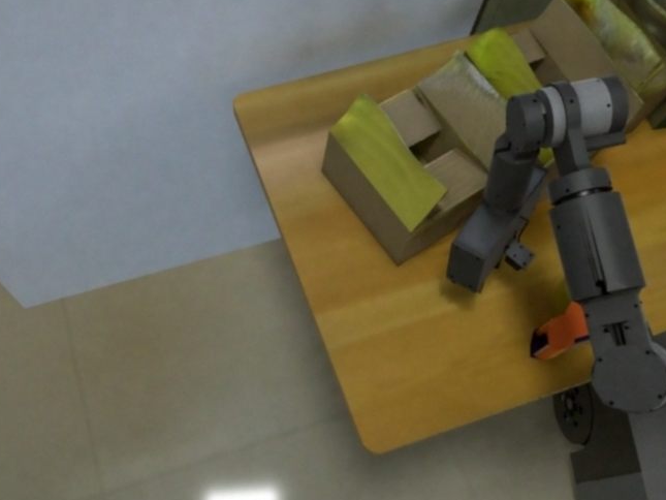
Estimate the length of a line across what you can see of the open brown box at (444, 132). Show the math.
Real size ≈ 25.3 cm
Opposite edges: (350, 208), (496, 91)
Size in pixels = √((496 − 350)² + (208 − 91)²) = 187 px
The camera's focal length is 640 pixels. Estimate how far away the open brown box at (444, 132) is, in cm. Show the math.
Distance from the camera = focal length × real size / size in pixels = 640 × 25.3 / 187 = 86.6 cm
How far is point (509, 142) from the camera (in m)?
0.671
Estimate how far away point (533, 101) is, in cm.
61.9
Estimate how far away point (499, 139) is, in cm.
68.4
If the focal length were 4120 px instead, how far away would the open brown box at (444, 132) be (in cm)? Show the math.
Distance from the camera = focal length × real size / size in pixels = 4120 × 25.3 / 187 = 557.4 cm
